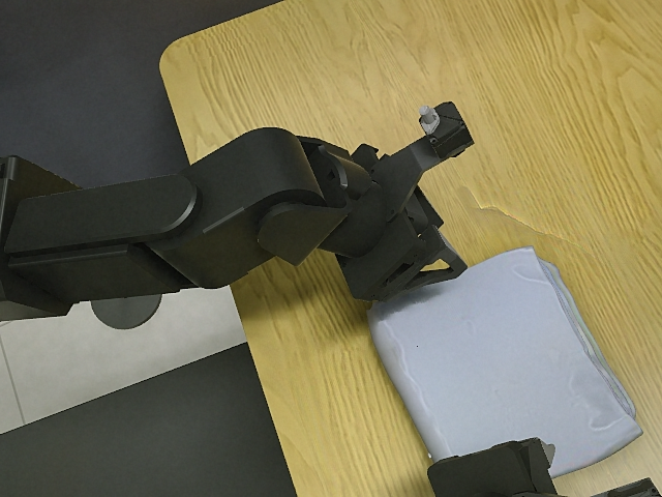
From the viewpoint of this photo, the point at (488,262) is 686 mm away.
From the look of it, the point at (630,133) is 746 mm from the camera.
The depth at the point at (274,5) is 843 mm.
From the lens, the point at (493,194) is about 737 mm away.
Of the point at (261,213) and the point at (576,413), the camera is closer to the point at (261,213).
From the lens, the point at (178,109) is about 807 mm away.
The actual distance between the point at (493,194) and the point at (576,413) is close to 217 mm.
